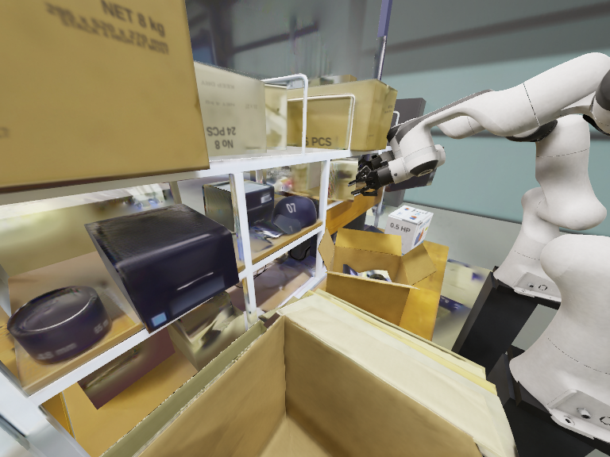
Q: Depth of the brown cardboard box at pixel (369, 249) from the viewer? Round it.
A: 39 inches
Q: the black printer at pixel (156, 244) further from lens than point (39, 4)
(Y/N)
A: Y
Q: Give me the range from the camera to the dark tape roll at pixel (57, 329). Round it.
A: 13 inches
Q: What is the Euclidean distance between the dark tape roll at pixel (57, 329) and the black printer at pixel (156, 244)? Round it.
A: 7 inches
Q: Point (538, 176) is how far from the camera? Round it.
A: 28 inches
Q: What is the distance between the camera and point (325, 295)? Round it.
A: 26 inches
